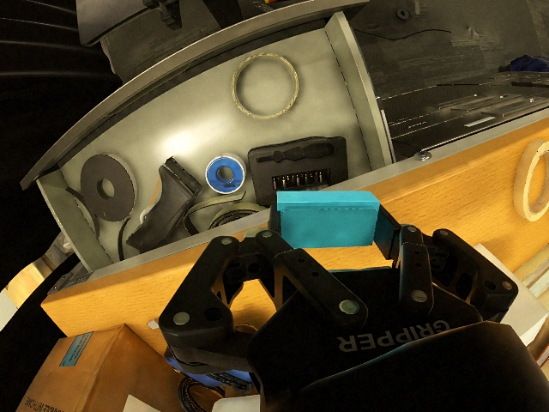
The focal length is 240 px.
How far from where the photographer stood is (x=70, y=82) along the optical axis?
0.626 meters

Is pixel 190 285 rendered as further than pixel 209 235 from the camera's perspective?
No

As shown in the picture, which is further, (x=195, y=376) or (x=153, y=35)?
(x=153, y=35)

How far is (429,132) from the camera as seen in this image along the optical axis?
0.950 ft

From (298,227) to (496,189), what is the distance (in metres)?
0.233

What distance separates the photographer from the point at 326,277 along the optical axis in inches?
3.06

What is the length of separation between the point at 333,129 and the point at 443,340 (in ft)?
1.040

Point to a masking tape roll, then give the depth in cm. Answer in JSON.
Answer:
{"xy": [527, 157], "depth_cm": 16.2}

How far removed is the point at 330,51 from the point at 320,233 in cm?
26.0

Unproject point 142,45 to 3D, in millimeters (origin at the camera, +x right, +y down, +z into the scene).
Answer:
(-648, -791, 897)

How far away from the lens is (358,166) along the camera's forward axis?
33.6 cm

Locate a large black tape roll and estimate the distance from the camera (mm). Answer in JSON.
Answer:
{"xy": [126, 203], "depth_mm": 335}

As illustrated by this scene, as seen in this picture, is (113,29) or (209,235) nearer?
(209,235)

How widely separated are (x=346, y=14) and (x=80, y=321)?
59.2cm

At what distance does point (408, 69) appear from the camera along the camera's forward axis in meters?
0.957

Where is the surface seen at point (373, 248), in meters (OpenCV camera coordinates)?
(0.091, 0.039, 0.209)

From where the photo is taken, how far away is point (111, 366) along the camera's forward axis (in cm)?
19.6

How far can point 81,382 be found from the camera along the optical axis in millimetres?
166

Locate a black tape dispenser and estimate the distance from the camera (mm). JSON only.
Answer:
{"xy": [154, 223], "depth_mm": 320}

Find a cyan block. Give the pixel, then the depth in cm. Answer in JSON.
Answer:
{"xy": [348, 227], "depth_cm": 14.3}

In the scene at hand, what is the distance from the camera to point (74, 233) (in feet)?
1.072
